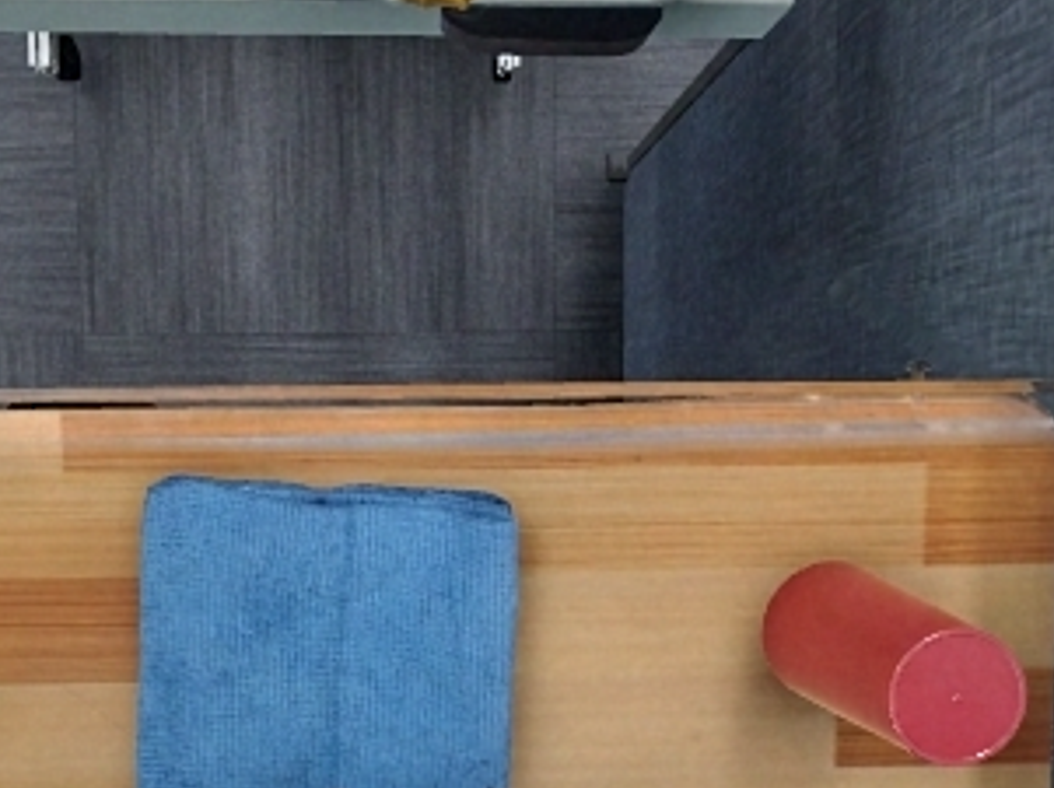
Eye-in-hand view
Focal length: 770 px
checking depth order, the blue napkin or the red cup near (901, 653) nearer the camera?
The red cup
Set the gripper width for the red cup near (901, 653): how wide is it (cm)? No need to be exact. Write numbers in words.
Three centimetres
